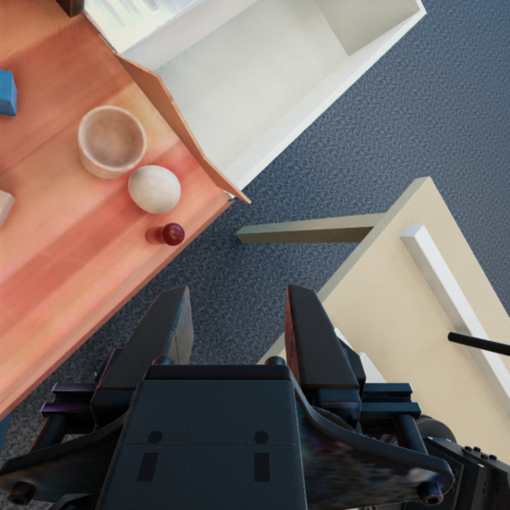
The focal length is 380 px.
tool tip to the beige container: 0.202 m
the dark red wooden pin distance (gripper tips): 0.172 m
the white ball fingertip range: 0.186 m
tool-frame planar end effector move to point <455, 468>: 0.147 m to the right, 0.172 m down
fingertips to point <418, 217> along approach axis: 0.295 m
fingertip-to-point <446, 336> displacement: 0.243 m to the right, 0.231 m down, 0.248 m forward
axial distance tip to point <455, 468>: 0.046 m
